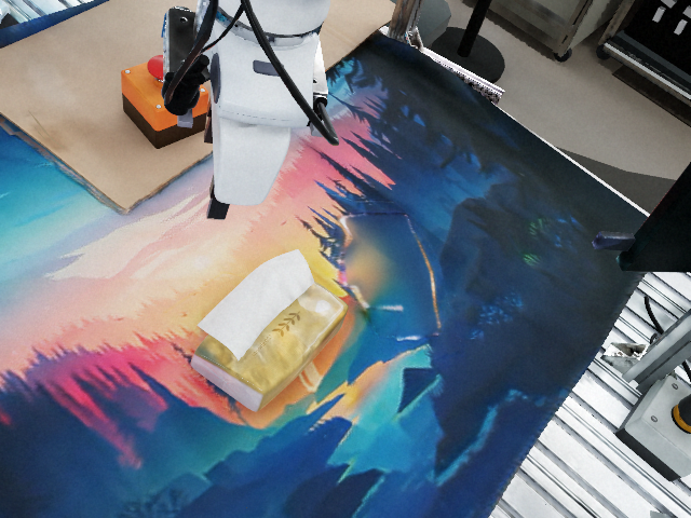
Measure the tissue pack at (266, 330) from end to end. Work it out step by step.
Actual size ~ 14.3 cm
Endpoints: (212, 383), (317, 282)
Size in pixels = sqrt((317 - 212)**2 + (383 - 282)**2) = 146 px
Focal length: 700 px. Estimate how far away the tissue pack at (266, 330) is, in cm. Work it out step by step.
Depth = focal length * actual size / size in pixels = 700 * 14.3 / 146 = 68.6 cm
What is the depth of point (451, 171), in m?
0.93
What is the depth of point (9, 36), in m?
0.88
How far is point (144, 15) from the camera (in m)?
0.96
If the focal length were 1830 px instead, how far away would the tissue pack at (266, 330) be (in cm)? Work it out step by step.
Depth = focal length * actual size / size in pixels = 1830 * 14.3 / 146 = 179.2 cm
